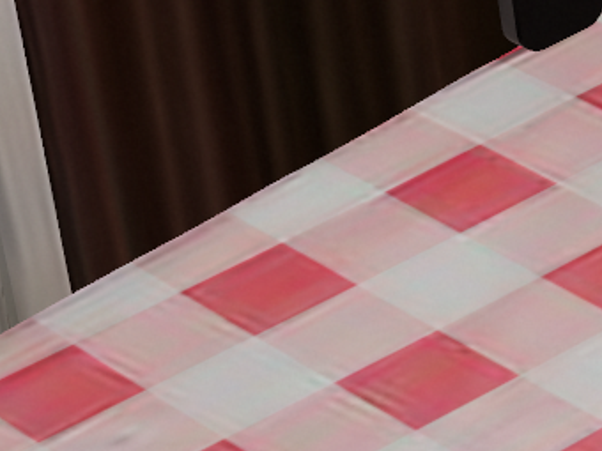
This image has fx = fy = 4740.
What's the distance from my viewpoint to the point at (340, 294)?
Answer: 1.47 m.
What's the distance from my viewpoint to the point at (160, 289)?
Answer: 1.49 m.
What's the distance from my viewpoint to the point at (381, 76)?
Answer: 1.94 m.
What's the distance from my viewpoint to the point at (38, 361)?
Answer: 1.46 m.
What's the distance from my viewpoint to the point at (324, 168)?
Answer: 1.54 m.
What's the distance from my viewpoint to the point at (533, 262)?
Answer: 1.47 m.
